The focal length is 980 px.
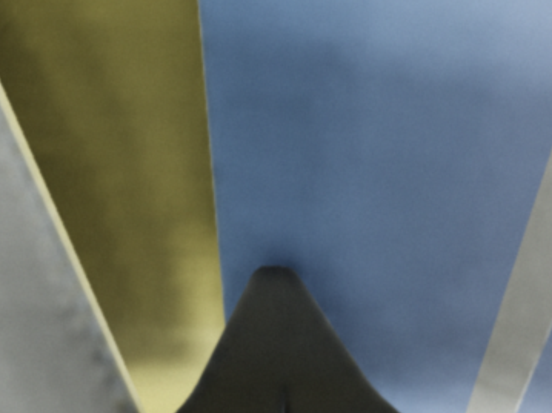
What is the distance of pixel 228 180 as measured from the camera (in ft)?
0.34

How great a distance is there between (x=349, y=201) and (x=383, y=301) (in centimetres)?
1.7

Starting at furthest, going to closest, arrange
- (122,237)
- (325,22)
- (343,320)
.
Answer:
(122,237) → (343,320) → (325,22)

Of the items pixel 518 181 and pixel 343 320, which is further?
pixel 343 320

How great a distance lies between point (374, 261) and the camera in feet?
0.35

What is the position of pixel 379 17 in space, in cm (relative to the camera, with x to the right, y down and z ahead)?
(0.8, -1.5, 8.0)

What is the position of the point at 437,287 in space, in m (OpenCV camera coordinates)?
(0.017, 0.009, 0.106)

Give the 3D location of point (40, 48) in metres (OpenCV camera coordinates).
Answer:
(-0.027, -0.018, 0.113)

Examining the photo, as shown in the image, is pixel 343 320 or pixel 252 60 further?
pixel 343 320

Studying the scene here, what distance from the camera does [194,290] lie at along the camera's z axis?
15.4cm

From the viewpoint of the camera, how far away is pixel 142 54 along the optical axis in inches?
4.53

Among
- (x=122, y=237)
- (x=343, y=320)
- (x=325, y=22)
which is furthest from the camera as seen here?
(x=122, y=237)

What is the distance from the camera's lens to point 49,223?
6.3cm

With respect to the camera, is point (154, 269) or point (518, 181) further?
point (154, 269)

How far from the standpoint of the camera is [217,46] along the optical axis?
0.291 feet

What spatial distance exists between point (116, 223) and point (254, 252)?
3.4 centimetres

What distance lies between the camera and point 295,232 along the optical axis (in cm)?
10.6

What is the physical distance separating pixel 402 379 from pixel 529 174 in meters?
0.04

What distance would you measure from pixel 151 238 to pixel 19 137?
4.9 centimetres

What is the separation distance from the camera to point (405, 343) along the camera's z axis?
0.12 meters

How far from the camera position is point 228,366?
0.279 ft

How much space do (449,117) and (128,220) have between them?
2.54 inches
